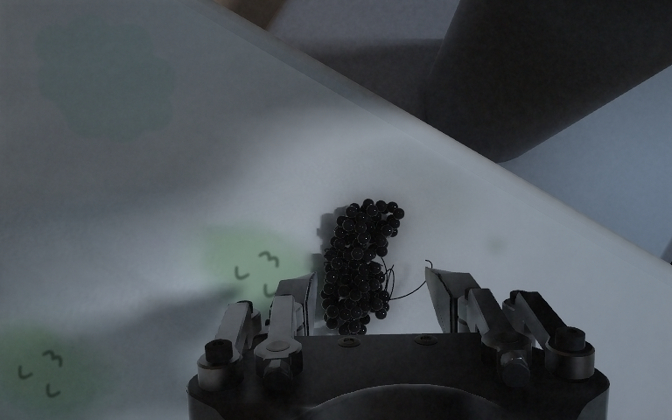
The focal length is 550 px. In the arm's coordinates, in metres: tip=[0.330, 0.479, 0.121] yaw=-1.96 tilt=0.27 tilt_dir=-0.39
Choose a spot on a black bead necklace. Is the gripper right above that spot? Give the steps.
Black bead necklace: pixel (344, 223)
Where the gripper would land: (368, 272)
Offset right in the image ≈ -0.012 m
Offset up in the image ≈ 0.026 m
Image right, in the arm's axes = (cos(yaw), sin(yaw)) = (cos(-1.96), sin(-1.96)) = (-0.379, -0.925)
Image up, in the arm's axes = (-sin(yaw), cos(yaw)) = (0.925, -0.379)
Move = offset right * image right + offset up * image up = -0.012 * (-0.379, -0.925) + 0.026 * (0.925, -0.379) = (0.029, 0.001) m
Target = tip + move = (0.330, 0.479) + (0.029, 0.001) = (0.359, 0.480) m
Length of the move = sqrt(0.029^2 + 0.001^2) = 0.029 m
Lined up (within 0.02 m)? 0.029 >= 0.02, so no
